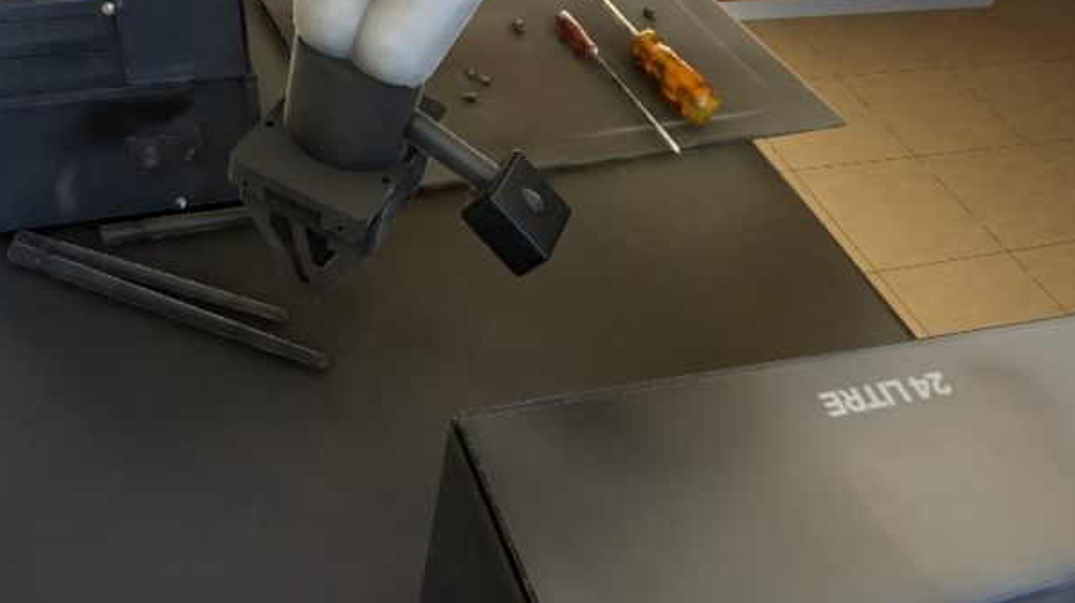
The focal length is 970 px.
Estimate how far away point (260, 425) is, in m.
0.54
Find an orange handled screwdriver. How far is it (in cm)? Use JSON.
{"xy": [688, 98], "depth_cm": 76.4}
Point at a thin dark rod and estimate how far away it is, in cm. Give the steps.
Position in the image: (143, 294)
Edges: (9, 249), (325, 363)
Size in pixels = √((325 - 9)² + (363 - 249)²) = 336 px
Physical size ≈ 20.8 cm
Distance from the camera = focal length · physical size / size in pixels = 970 · 20.8 / 336 = 60.0 cm
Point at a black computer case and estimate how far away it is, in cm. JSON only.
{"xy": [1002, 593], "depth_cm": 29.3}
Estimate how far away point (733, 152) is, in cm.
77.9
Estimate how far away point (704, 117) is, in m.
0.77
